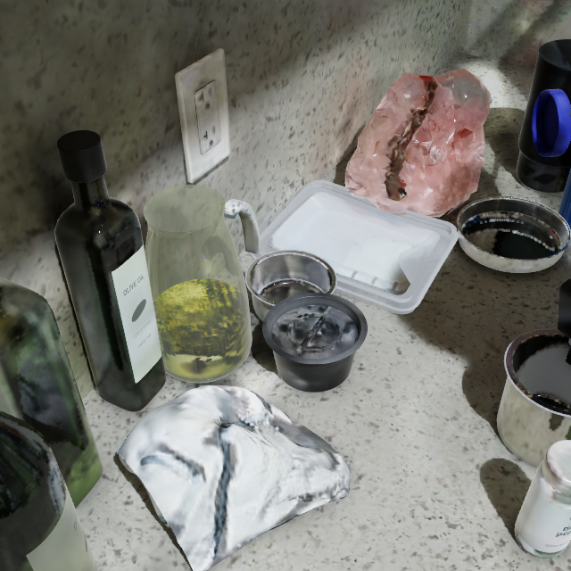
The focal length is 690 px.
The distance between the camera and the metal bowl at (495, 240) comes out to 854 millimetres.
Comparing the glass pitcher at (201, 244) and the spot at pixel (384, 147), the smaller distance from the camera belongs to the glass pitcher at (201, 244).
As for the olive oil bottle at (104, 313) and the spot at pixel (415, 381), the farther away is the spot at pixel (415, 381).
